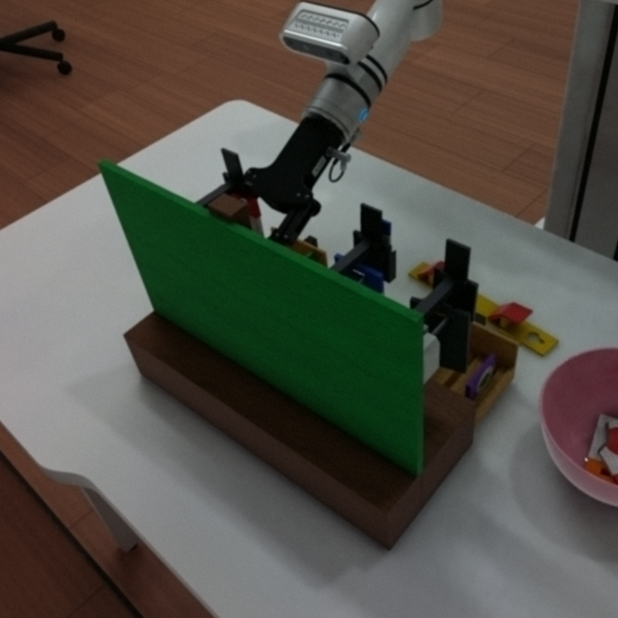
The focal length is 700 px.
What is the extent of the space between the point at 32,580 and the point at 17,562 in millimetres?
58

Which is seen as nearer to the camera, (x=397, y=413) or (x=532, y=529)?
(x=397, y=413)

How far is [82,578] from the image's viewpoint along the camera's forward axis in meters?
1.406

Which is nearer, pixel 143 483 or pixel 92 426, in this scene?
pixel 143 483

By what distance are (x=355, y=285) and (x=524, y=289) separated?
0.391 m

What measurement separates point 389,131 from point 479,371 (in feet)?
6.197

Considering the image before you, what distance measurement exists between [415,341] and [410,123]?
2.115 metres

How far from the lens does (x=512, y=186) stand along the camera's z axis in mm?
2134

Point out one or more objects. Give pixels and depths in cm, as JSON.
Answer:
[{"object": "rack", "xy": [329, 352], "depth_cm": 54.5}, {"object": "hook", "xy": [371, 252], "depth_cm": 57.5}, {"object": "yellow bar", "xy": [504, 319], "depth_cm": 74.7}, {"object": "purple packet", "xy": [483, 371], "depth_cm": 66.4}]

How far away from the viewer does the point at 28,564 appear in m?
1.440

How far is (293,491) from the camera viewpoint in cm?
65.2

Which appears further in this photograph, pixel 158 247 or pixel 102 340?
pixel 102 340

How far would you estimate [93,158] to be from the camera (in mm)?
2508

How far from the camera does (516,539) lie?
0.595 metres

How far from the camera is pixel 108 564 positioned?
55.88 inches

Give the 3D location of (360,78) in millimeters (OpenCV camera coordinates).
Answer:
(52, -234, 710)

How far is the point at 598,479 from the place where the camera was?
1.785 feet

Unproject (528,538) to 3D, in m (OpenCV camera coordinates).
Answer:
(0.187, 0.195, 0.594)
